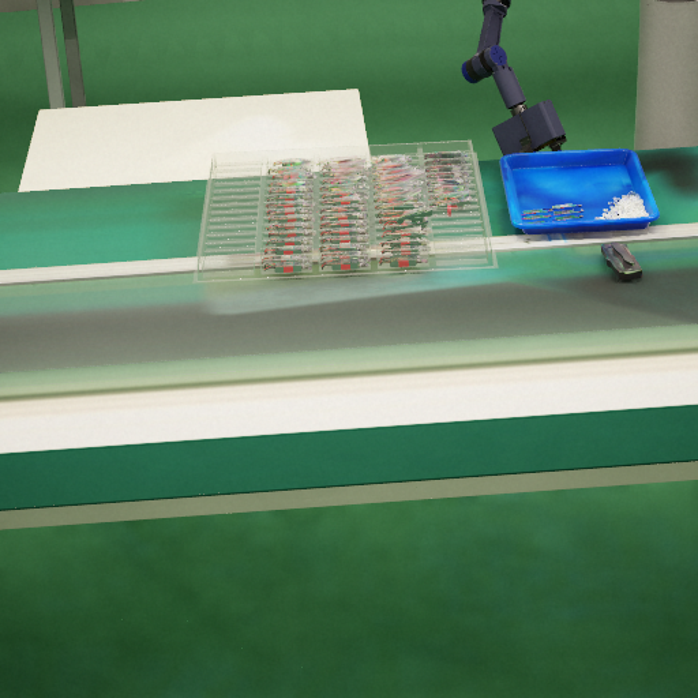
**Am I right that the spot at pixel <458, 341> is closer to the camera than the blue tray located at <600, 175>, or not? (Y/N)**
Y

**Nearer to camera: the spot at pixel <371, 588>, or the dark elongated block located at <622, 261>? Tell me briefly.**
The dark elongated block located at <622, 261> is closer.

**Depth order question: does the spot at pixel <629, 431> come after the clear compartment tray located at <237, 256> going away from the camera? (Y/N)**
N

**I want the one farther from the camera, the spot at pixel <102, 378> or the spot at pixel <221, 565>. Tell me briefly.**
The spot at pixel <221, 565> is farther.

